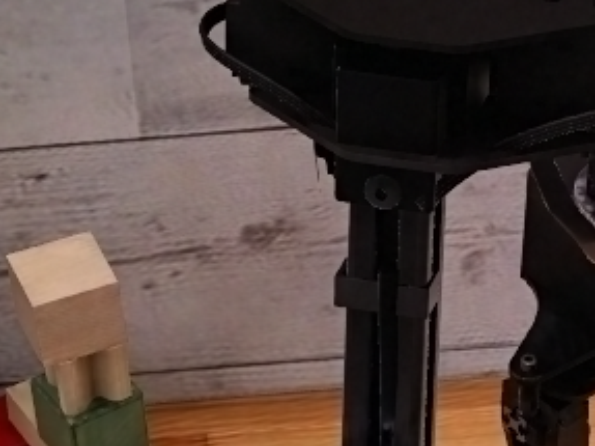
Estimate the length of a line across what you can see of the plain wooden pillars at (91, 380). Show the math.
True size: about 2.5 cm
Edges: (58, 391), (128, 370)
Size in pixels = sqrt((128 - 58)^2 + (391 - 370)^2) = 73 px
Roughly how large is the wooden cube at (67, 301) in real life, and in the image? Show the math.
True size: about 3.9 cm
Edges: (51, 242), (83, 354)
Size in pixels = sqrt((83 - 51)^2 + (354 - 242)^2) = 116 px
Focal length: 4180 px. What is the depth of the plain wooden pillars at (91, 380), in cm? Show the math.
Distance = focal length * true size / size in pixels = 4180 * 2.5 / 73 = 143.2 cm
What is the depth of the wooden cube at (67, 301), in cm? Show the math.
Distance = focal length * true size / size in pixels = 4180 * 3.9 / 116 = 140.5 cm
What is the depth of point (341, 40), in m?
0.993
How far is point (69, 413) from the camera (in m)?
1.406
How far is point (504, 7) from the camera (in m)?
0.986
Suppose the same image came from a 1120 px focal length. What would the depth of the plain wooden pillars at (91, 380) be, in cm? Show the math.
Distance = focal length * true size / size in pixels = 1120 * 2.5 / 73 = 38.4 cm
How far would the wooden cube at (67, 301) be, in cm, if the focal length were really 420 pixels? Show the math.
Distance = focal length * true size / size in pixels = 420 * 3.9 / 116 = 14.1 cm
